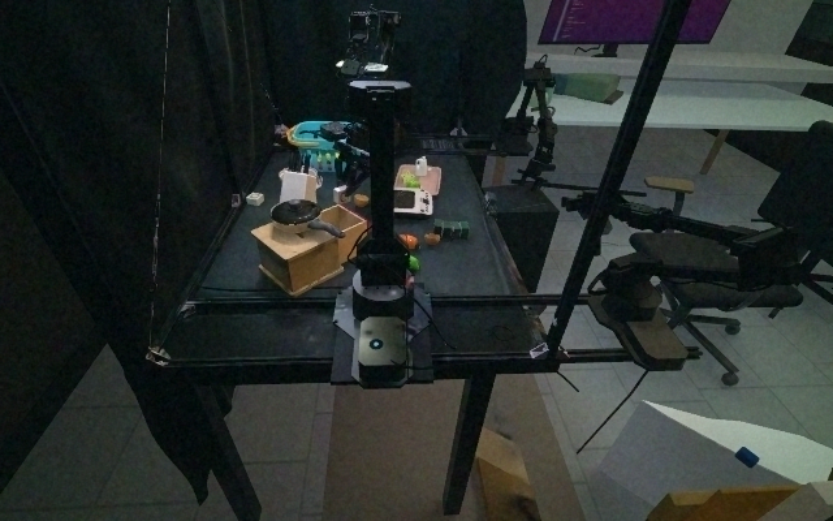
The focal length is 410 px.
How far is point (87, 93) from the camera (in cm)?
61.3
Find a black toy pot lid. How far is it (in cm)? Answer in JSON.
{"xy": [288, 216], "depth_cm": 89.9}
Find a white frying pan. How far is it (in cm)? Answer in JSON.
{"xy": [318, 227], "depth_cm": 89.9}
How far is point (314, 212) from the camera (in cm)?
91.9
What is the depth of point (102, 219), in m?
0.649
